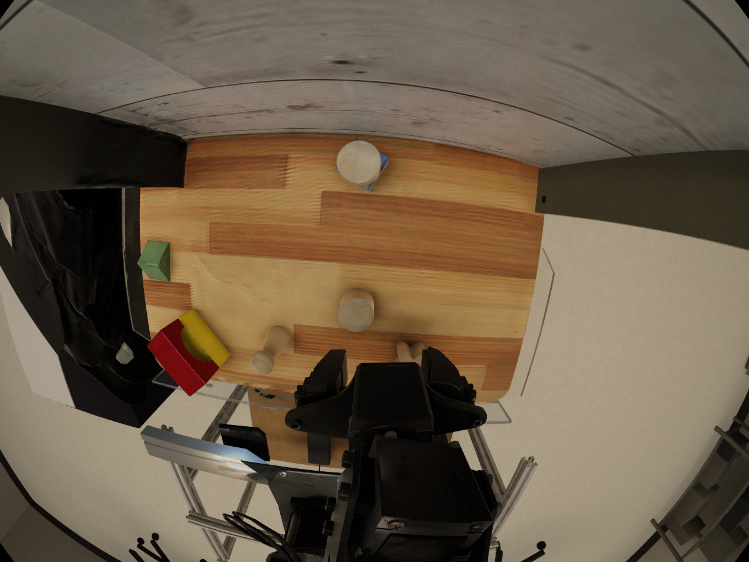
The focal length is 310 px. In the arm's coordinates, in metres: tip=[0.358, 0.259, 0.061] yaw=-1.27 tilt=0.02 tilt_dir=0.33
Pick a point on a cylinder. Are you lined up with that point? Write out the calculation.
Cylinder: at (354, 168)
Spot straight below the gripper: (381, 321)
Gap right in the image ≈ -0.019 m
Gap up in the image ≈ 0.126 m
Image right, in the arm's axes = (cos(yaw), sin(yaw)) = (cos(-1.27), sin(-1.27)) = (0.296, -0.955)
Image up, in the arm's axes = (-sin(yaw), cos(yaw)) = (0.955, 0.296)
Move = gap right × image right + gap up × image up = -0.019 × (0.296, -0.955) + 0.126 × (0.955, 0.296) = (0.115, 0.055) m
New position = tip + move = (0.358, 0.259) + (0.115, 0.055) = (0.473, 0.314) m
Length of the move = √(0.115² + 0.055²) = 0.127 m
Lined up (within 0.02 m)? 0.127 ≥ 0.02, so no
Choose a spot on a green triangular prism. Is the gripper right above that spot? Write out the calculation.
Green triangular prism: at (154, 255)
Spot straight below the gripper: (381, 321)
Gap right in the image ≈ -0.219 m
Gap up in the image ≈ 0.066 m
Image right, in the arm's axes = (cos(yaw), sin(yaw)) = (cos(-1.27), sin(-1.27)) = (0.296, -0.955)
Image up, in the arm's axes = (-sin(yaw), cos(yaw)) = (0.955, 0.296)
Move = gap right × image right + gap up × image up = -0.219 × (0.296, -0.955) + 0.066 × (0.955, 0.296) = (-0.002, 0.229) m
New position = tip + move = (0.358, 0.259) + (-0.002, 0.229) = (0.356, 0.488) m
Length of the move = √((-0.002)² + 0.229²) = 0.229 m
Lined up (within 0.02 m)? 0.229 ≥ 0.02, so no
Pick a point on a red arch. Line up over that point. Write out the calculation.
Red arch: at (178, 363)
Spot straight below the gripper: (381, 321)
Gap right in the image ≈ -0.176 m
Gap up in the image ≈ -0.021 m
Image right, in the arm's axes = (cos(yaw), sin(yaw)) = (cos(-1.27), sin(-1.27)) = (0.296, -0.955)
Image up, in the arm's axes = (-sin(yaw), cos(yaw)) = (0.955, 0.296)
Move = gap right × image right + gap up × image up = -0.176 × (0.296, -0.955) + (-0.021) × (0.955, 0.296) = (-0.072, 0.162) m
New position = tip + move = (0.358, 0.259) + (-0.072, 0.162) = (0.286, 0.421) m
Length of the move = √((-0.072)² + 0.162²) = 0.177 m
Lined up already (within 0.02 m)? 0.177 ≥ 0.02, so no
